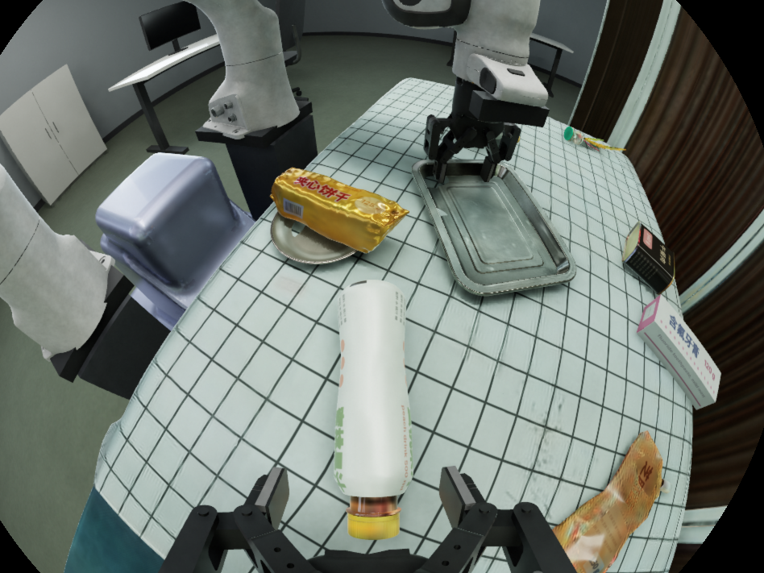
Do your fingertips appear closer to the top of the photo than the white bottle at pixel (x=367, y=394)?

no

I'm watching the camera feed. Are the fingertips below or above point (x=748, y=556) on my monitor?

above

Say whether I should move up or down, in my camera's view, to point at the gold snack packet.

up

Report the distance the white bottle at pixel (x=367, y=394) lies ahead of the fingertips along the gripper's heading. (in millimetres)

58 mm

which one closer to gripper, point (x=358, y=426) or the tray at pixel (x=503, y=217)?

point (x=358, y=426)

